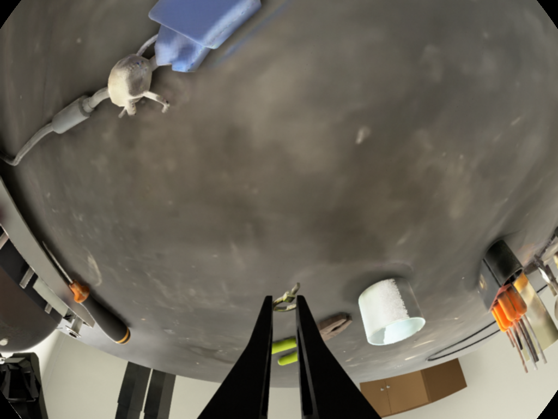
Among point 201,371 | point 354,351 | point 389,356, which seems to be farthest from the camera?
point 201,371

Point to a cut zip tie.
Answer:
(288, 297)

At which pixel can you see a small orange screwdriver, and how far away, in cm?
(501, 297), 14.4 cm

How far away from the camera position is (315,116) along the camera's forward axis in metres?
0.101

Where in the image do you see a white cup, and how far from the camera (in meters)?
(382, 325), 0.146 meters

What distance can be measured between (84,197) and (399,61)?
213 mm

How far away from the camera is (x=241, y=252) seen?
0.153 meters

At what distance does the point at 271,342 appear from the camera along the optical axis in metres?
0.100

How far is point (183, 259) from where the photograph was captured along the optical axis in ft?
0.518

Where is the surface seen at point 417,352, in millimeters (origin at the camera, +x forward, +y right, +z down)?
(338, 279, 286)

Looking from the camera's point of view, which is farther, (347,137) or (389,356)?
(389,356)

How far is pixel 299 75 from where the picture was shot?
0.090 m

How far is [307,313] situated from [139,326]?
275 mm

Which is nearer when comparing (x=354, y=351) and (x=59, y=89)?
(x=59, y=89)

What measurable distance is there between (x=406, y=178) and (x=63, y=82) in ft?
0.709

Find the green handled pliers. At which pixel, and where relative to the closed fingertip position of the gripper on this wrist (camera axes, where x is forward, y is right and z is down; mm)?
(327, 332), offset (96, 48, 79)

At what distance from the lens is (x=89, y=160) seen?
109 mm

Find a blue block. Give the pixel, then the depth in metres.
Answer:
[183, 46], 0.070 metres

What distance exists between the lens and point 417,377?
1125 mm

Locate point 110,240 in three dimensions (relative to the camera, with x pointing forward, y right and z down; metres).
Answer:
(0.149, -0.136, 0.025)

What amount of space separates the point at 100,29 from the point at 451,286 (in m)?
0.359

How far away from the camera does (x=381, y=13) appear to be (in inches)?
2.74

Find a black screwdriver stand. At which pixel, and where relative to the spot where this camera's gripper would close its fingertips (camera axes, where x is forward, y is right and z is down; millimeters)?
(491, 279), offset (40, 215, 23)
